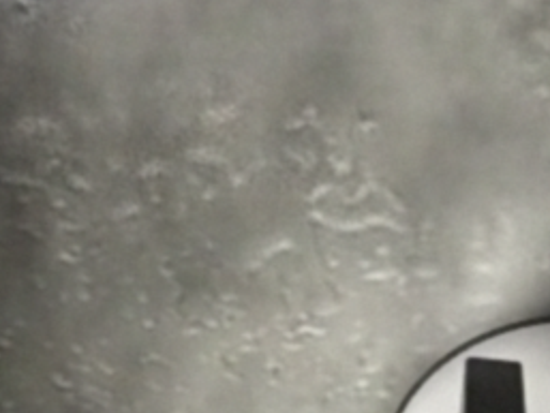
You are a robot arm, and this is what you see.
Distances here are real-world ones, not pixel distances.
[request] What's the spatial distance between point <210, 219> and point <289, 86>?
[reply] Around 0.033 metres.
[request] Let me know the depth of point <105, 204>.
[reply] 0.264 metres from the camera.
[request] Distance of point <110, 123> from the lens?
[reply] Looks like 0.257 metres.
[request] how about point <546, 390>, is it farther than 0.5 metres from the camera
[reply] no
